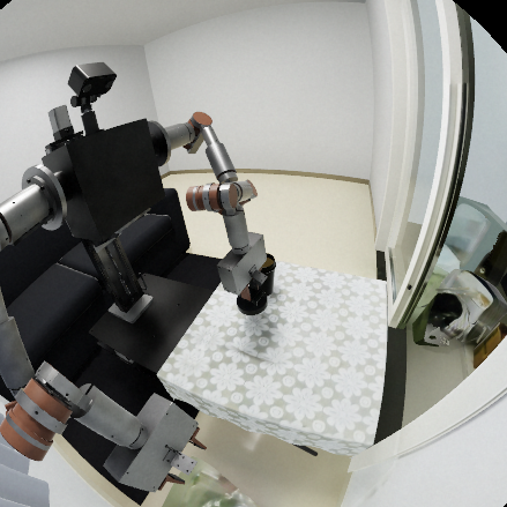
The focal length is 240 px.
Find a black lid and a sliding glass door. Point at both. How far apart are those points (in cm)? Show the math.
Black lid: at (259, 296), depth ≈ 66.7 cm
Sliding glass door: at (438, 109), depth ≈ 61.3 cm
Difference in the image plane ≈ 115.3 cm
Depth difference = 66.7 - 61.3 = 5.4 cm
Distance = √(difference in the image plane² + depth difference²) = √(115.3² + 5.4²) = 115.4 cm
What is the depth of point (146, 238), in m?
1.56
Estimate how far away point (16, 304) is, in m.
1.15
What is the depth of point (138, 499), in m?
0.70
